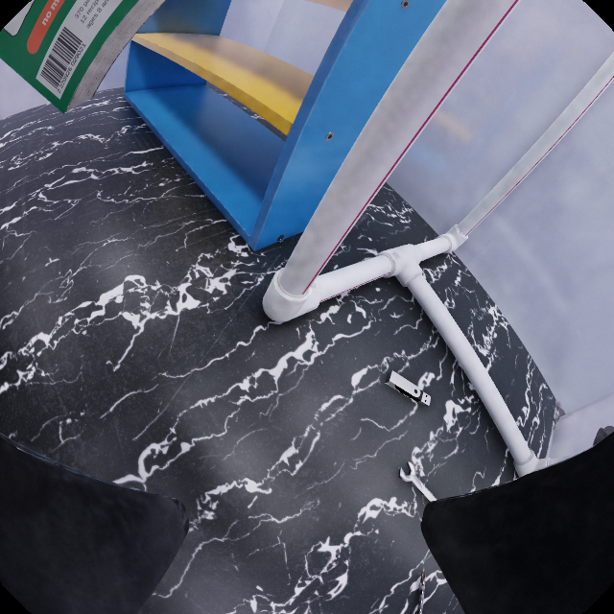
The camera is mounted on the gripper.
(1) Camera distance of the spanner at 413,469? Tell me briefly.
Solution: 226 mm from the camera.
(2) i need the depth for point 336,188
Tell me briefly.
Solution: Maybe 145 mm.
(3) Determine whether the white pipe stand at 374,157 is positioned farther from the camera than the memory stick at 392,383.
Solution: No
